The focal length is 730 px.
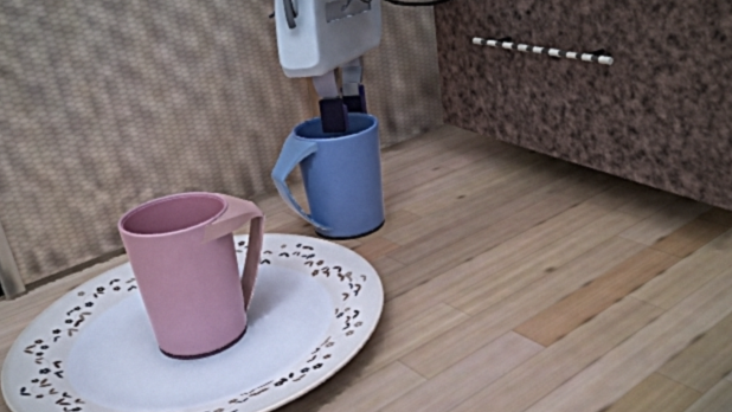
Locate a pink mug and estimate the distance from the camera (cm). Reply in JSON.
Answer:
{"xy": [194, 262], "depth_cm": 49.1}

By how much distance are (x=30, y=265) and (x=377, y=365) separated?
35.5cm

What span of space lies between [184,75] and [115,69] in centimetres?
6.6

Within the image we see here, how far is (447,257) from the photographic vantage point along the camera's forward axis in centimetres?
62.7

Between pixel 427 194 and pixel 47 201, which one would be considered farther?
pixel 427 194

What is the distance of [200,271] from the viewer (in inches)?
19.52

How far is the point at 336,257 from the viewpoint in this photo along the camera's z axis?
1.984 ft

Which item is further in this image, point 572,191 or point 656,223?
point 572,191

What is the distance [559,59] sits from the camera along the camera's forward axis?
0.665 m

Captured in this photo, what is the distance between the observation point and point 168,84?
0.707 metres

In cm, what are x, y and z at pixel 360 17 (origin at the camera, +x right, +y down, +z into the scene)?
(-0.5, -17.9, 69.9)

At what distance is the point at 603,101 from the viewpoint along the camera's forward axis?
63.5 centimetres

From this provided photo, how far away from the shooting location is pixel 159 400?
0.482 m

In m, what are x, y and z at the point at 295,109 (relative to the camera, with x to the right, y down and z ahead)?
(-0.076, -0.105, 0.803)

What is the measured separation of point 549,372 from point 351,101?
1.165 feet

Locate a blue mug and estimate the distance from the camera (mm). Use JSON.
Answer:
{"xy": [341, 210], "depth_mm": 671}

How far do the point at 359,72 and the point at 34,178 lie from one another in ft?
1.017

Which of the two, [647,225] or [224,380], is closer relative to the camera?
[224,380]

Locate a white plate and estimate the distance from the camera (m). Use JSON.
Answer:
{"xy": [70, 381], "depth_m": 0.503}

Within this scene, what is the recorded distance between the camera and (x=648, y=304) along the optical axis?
1.706ft
